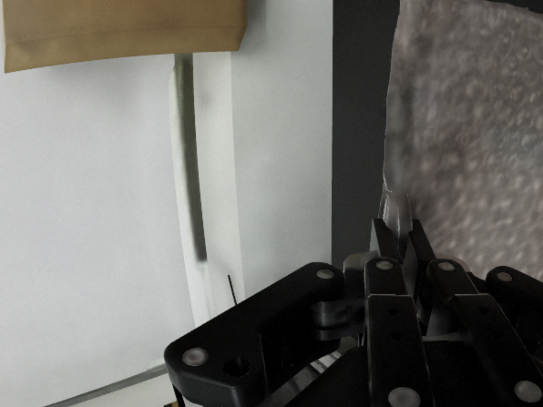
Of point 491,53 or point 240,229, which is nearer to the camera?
point 491,53

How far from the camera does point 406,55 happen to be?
13.9 centimetres

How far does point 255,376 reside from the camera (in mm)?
80

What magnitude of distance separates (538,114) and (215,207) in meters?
0.789

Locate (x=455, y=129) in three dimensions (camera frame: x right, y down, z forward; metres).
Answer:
(0.074, -0.031, 0.154)

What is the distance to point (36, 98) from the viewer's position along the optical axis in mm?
719

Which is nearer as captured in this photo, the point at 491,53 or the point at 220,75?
the point at 491,53

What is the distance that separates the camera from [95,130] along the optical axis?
80.2cm

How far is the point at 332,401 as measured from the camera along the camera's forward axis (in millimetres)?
76

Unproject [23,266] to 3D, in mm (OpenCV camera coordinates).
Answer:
(-538, 127, 769)

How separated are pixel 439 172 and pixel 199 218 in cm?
85.9

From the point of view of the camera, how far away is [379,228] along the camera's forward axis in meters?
0.152

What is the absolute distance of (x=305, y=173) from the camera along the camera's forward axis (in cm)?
87.5

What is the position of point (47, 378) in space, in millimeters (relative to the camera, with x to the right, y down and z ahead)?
(-555, 408, 834)

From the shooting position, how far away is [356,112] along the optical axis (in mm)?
480

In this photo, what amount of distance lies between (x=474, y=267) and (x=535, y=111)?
83 mm

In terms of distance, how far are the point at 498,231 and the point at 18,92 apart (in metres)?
0.839

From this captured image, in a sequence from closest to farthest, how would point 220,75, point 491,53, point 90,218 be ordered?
point 491,53
point 220,75
point 90,218

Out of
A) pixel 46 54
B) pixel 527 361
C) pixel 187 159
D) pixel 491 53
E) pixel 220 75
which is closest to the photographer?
pixel 527 361

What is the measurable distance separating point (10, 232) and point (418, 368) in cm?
88.4

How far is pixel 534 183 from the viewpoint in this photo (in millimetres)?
166

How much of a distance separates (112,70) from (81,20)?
0.238 metres

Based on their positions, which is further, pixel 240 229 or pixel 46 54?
pixel 240 229
